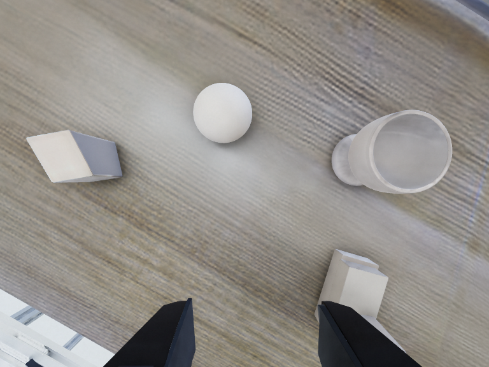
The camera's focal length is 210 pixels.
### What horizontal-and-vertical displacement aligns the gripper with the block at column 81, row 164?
left by 116 millimeters, up by 75 millimeters

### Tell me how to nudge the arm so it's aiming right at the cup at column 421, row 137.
right by 105 millimeters, up by 91 millimeters

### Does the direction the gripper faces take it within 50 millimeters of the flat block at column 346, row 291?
no

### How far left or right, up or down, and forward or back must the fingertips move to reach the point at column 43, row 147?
left by 135 millimeters, up by 85 millimeters, forward by 41 millimeters

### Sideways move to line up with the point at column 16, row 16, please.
left by 195 millimeters

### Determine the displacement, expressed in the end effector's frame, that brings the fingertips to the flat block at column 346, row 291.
right by 67 millimeters, down by 15 millimeters, forward by 53 millimeters

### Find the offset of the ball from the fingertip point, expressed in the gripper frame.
left by 19 millimeters, up by 109 millimeters, forward by 42 millimeters

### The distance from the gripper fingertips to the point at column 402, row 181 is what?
122 millimeters

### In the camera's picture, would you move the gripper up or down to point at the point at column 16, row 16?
up

